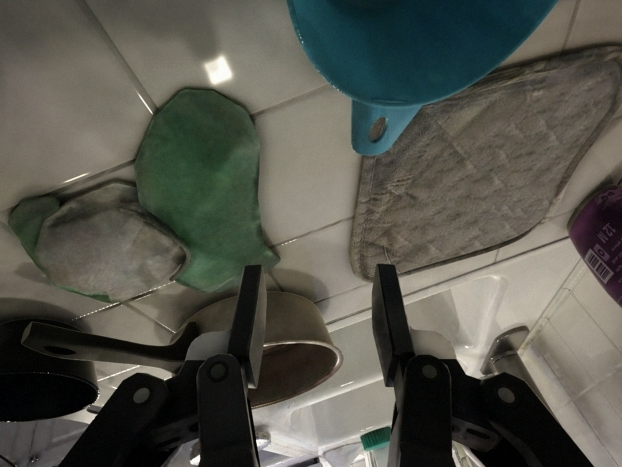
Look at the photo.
Of the green plastic jar lid located at (370, 442) and pixel (581, 64), which is a longer way from the camera?
Answer:
green plastic jar lid located at (370, 442)
Let me know the depth of pixel (83, 83). (in cm) Leave out the unit.
Answer:
15.6
What's the 3D distance pixel (82, 375) to the green plastic jar lid located at (370, 442), in cm? Leave out the unit.
Answer:
99.7
What is the Euclidean distance between pixel (316, 376) and pixel (440, 69), in cm? Leave out the unit.
Answer:
32.7
From where this photo was taken, how far away is pixel (530, 78), in cm? Leave out the unit.
Answer:
21.0
